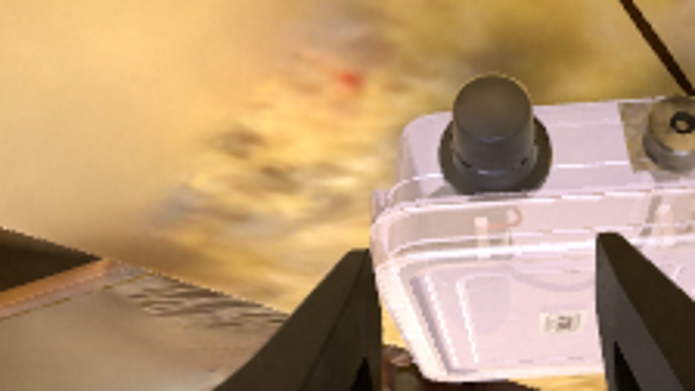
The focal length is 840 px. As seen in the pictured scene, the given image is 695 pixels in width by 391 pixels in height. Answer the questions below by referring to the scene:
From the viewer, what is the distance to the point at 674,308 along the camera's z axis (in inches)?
3.28

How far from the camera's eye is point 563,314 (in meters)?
0.173

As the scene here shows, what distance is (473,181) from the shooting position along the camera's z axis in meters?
0.140

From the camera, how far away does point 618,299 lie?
0.094 m

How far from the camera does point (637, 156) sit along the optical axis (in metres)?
0.139

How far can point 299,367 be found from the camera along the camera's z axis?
0.270 feet

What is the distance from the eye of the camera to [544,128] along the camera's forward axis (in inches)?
5.62

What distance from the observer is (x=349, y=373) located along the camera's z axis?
96 mm

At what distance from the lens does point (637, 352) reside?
0.087m
